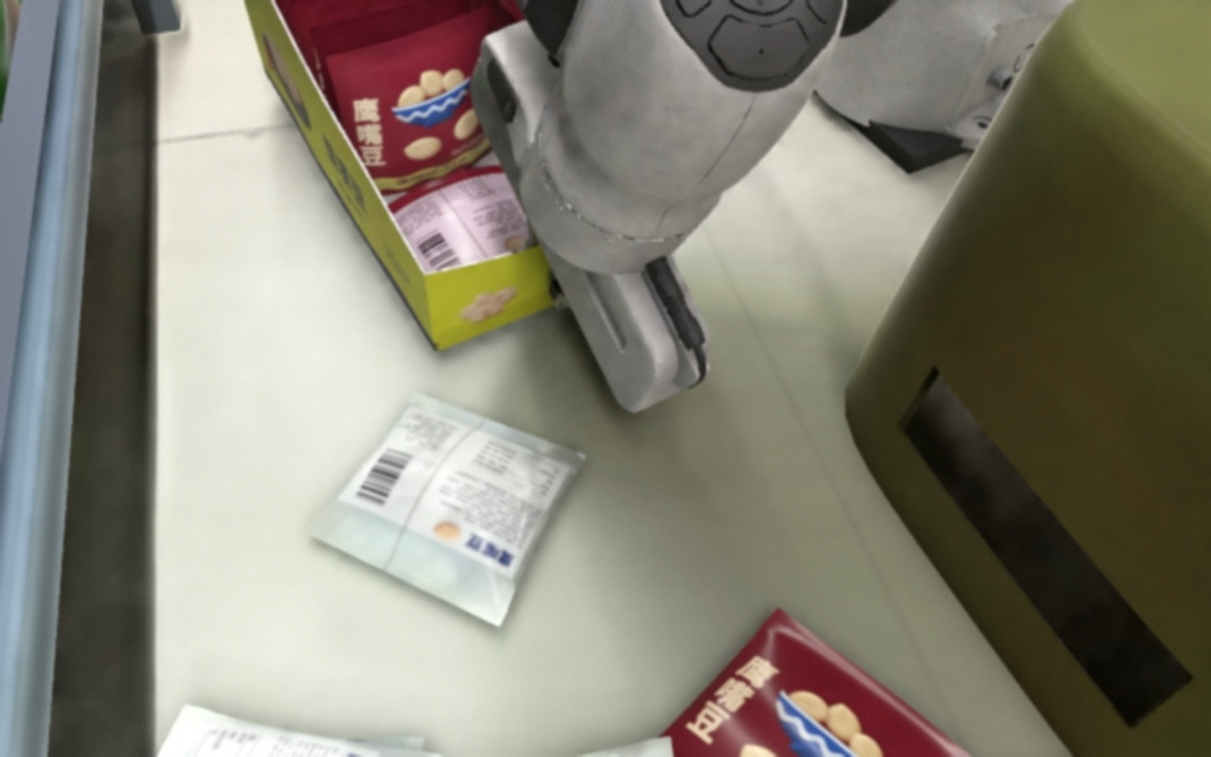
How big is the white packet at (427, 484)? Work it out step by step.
True size ≈ 10.4 cm
Edges: (367, 456), (537, 538)
Size in pixels = √((537 - 367)² + (538 - 456)²) = 189 px
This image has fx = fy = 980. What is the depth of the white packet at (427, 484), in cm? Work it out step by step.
Distance from the camera = focal length · true size / size in pixels = 980 · 10.4 / 189 = 53.9 cm
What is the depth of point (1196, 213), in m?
0.333
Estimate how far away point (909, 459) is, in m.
0.510
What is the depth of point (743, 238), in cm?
66.6
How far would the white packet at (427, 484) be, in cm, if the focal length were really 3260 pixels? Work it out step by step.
Distance from the camera = focal length · true size / size in pixels = 3260 · 10.4 / 189 = 179.4 cm
